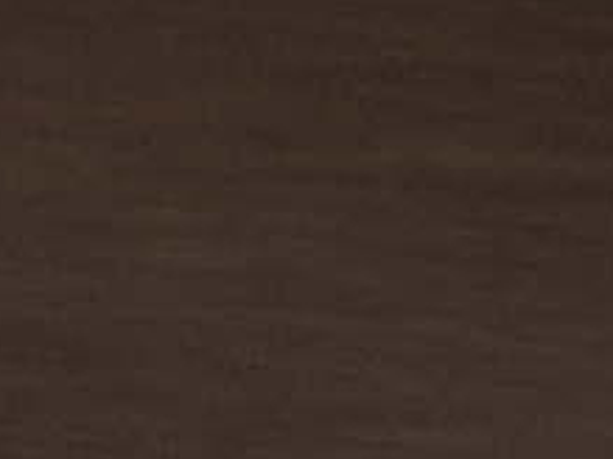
[request] How far back from the lens is the point at [32, 163]?
[reply] The depth is 1051 mm.
[request] For this image, determine the depth of the point at [401, 362].
[reply] The depth is 1075 mm.
[request] I want to know how far the point at [589, 449] is from the camera.
[reply] 1086 mm from the camera.
[request] Need depth of the point at [365, 449] from the camera.
[reply] Its depth is about 1085 mm.
[request] How far is it from the point at [589, 449] over to the point at [32, 163]?
[reply] Close to 188 mm.
[request] Is the camera more than 560 mm away from the point at [328, 306]?
[reply] yes
[request] Give me the depth of the point at [104, 314].
[reply] 1068 mm, roughly.
[request] What is the distance between the camera and the point at [401, 26]?
[reply] Depth: 1039 mm.
